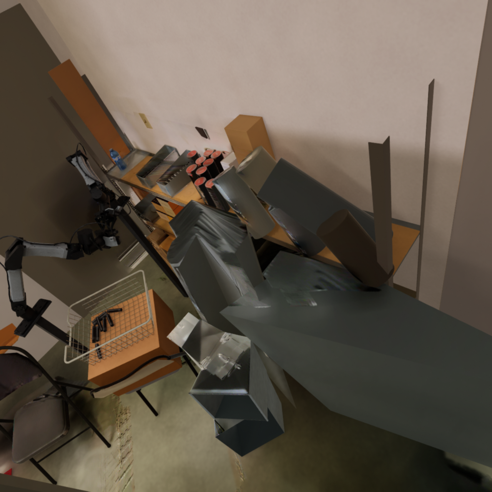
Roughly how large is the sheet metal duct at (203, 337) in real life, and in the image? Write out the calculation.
Physical size ~ 19.0 cm
Edge pixels: (191, 358), (211, 325)
Size in the image = sqrt((211 - 191)**2 + (358 - 325)**2) = 39 px
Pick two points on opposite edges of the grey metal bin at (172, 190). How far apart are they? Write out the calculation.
Physical size ~ 15.6 cm
Edge pixels: (170, 165), (188, 183)
Size in the image = sqrt((188 - 170)**2 + (183 - 165)**2) = 25 px
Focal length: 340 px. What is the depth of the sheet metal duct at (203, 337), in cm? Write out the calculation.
Depth = focal length * physical size / size in the image = 340 * 19.0 / 39 = 165.6 cm
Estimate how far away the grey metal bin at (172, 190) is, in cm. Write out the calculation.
Depth = focal length * physical size / size in the image = 340 * 15.6 / 25 = 212.2 cm
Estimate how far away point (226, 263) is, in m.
1.461
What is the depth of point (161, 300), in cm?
217.4
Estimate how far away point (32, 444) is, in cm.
203.1
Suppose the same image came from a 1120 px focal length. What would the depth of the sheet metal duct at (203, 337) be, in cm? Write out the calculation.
Depth = focal length * physical size / size in the image = 1120 * 19.0 / 39 = 545.6 cm
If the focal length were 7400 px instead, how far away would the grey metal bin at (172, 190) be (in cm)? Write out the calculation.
Depth = focal length * physical size / size in the image = 7400 * 15.6 / 25 = 4617.6 cm
